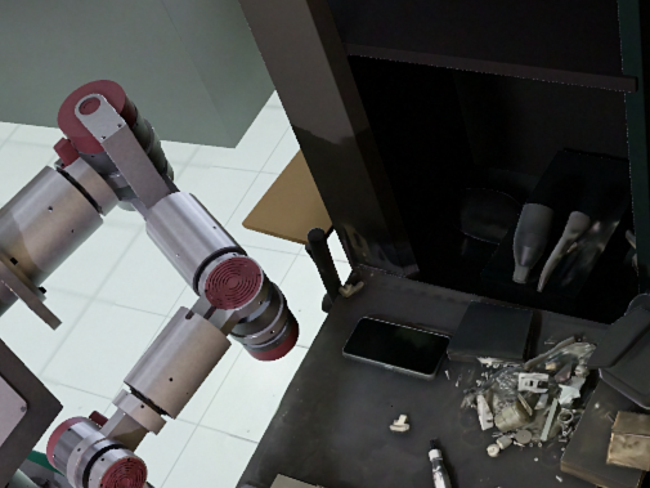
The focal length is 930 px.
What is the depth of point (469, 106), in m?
1.825
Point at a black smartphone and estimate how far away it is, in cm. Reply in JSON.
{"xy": [370, 341], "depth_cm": 149.4}
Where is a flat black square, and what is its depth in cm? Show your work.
Location: (488, 339)
Opposite edges: (456, 329), (531, 341)
Size in pixels = √((531 - 456)² + (341 - 329)²) = 76 px
True size ≈ 11.4 cm
Distance = focal length · true size / size in pixels = 930 · 11.4 / 76 = 139.5 cm
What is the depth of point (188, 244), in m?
1.148
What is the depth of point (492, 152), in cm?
189.4
